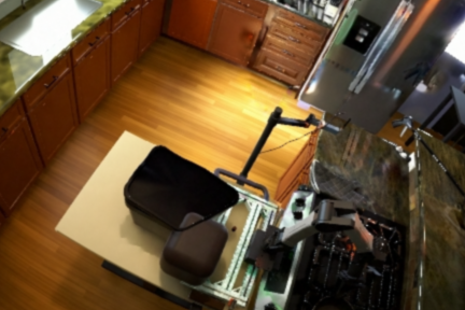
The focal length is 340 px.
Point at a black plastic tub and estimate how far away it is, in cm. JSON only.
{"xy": [164, 174], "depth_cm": 128.1}
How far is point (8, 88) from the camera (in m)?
1.520
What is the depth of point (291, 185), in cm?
203.1
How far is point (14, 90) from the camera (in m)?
1.522
